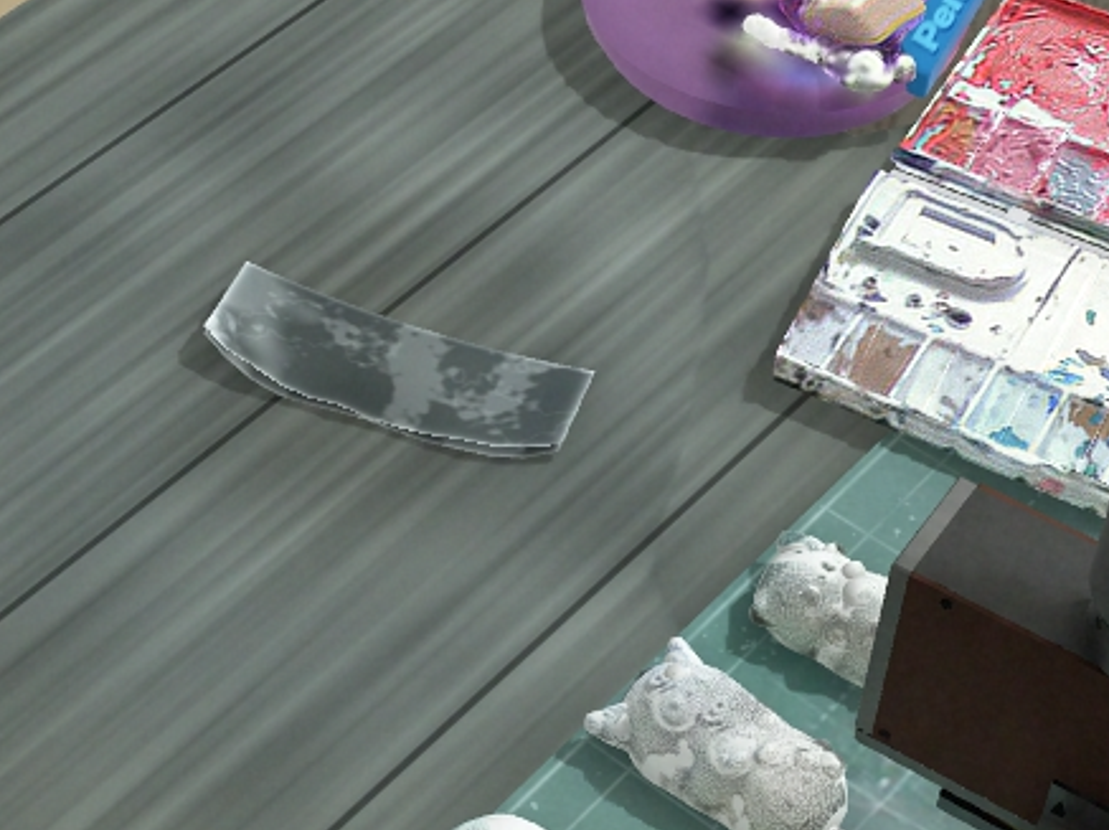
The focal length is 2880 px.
(1) In the real world, how long is the grey curved strip at (267, 308)?
[a] 152 mm
[b] 97 mm
Solution: a
(2) Looking at this photo, what's the depth of the grey curved strip at (267, 308)?
[a] 754 mm
[b] 1175 mm
Solution: b
